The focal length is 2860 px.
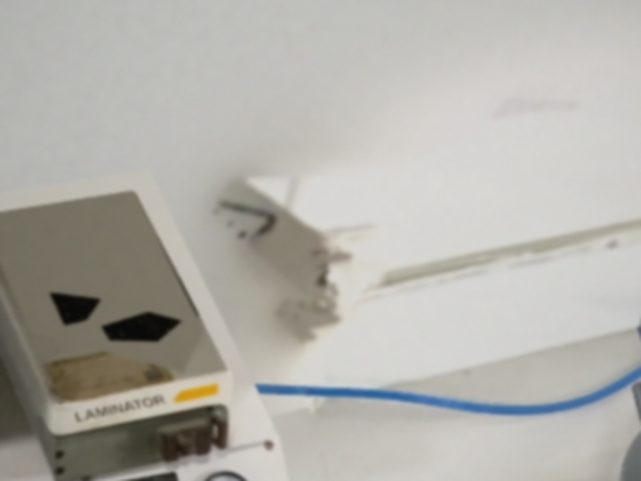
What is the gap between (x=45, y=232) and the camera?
2.17 m

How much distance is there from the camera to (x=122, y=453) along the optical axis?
81.27 inches

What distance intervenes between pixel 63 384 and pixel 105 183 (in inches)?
14.20

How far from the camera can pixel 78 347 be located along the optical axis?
6.776ft

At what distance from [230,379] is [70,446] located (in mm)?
124

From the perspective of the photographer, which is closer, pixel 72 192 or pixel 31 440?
pixel 31 440

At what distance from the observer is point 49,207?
2197 mm

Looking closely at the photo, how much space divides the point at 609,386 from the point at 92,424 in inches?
32.52

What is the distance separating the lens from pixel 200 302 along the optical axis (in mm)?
2243

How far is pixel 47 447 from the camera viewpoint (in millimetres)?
2063

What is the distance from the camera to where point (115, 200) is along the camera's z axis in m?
2.21

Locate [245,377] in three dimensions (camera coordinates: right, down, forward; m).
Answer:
(-0.057, 0.104, 2.174)

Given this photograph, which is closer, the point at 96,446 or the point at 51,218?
the point at 96,446

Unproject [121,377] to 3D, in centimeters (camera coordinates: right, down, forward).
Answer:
(-14.2, 9.8, 204.2)

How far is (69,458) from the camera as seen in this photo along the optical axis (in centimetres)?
204.9

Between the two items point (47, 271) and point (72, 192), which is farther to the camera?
point (72, 192)

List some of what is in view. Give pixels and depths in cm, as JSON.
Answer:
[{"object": "blue hose", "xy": [467, 406], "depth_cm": 266.1}]

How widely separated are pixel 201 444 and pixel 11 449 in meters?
0.14
